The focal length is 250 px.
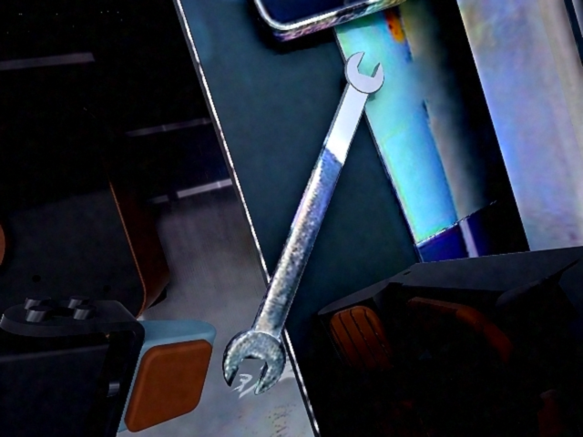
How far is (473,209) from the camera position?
11.1 cm

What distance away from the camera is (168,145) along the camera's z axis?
0.74 meters

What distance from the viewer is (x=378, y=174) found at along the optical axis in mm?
102

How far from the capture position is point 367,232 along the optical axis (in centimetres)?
9.9

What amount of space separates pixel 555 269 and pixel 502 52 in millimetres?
73

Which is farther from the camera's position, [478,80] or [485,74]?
[478,80]

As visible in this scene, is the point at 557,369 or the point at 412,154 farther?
the point at 412,154

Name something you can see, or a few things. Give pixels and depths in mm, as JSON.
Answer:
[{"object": "silver wrench", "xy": [290, 269], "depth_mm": 86}]

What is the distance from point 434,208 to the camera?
0.346 ft

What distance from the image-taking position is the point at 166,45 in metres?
0.76

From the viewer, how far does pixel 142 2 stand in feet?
1.82

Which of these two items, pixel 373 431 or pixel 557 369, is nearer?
pixel 557 369

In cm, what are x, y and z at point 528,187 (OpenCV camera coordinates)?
(7.2, -1.0, 7.5)

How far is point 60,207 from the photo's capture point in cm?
44.4

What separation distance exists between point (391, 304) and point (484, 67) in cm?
7.8

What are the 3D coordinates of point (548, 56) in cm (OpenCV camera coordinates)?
(6.6, -4.2, 6.4)

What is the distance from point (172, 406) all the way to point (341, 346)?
4.7 cm

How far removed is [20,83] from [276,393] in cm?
114.5
